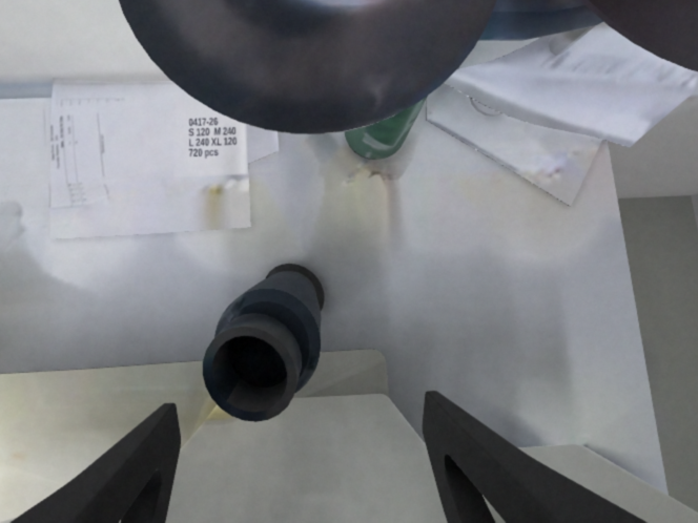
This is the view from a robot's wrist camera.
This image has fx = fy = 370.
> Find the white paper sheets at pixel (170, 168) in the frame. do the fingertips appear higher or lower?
lower
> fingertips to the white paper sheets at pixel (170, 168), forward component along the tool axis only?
approx. 9.3 inches
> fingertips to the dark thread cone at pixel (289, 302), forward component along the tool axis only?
approx. 1.3 inches
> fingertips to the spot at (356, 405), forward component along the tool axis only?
approx. 5.2 inches
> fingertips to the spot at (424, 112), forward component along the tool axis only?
approx. 10.2 inches
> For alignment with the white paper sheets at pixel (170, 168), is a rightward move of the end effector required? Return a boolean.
false
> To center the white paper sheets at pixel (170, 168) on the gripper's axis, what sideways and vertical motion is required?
left 4.1 inches; up 1.1 inches
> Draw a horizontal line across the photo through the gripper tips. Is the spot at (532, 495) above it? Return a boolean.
false
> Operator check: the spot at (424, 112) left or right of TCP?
right
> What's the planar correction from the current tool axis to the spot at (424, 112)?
right 4.6 inches; up 2.9 inches
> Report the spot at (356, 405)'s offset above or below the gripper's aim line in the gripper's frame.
down 5.0 inches
